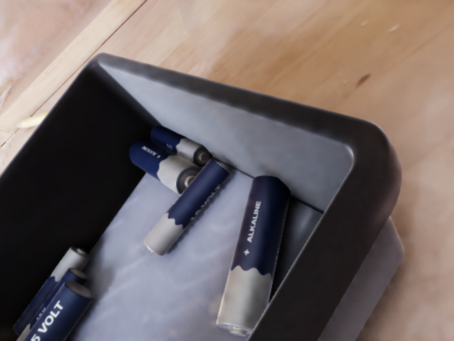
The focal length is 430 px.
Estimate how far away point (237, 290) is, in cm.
12.9
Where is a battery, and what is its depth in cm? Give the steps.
Position in the image: (213, 178)
Opposite edges: (150, 251), (221, 165)
Span in the image = sqrt((221 - 150)^2 + (251 - 165)^2) = 112 px
True span ≈ 4.4 cm
Depth = focal length * true span / span in the image = 430 * 4.4 / 112 = 16.9 cm
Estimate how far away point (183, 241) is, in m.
0.17
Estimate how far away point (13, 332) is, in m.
0.20
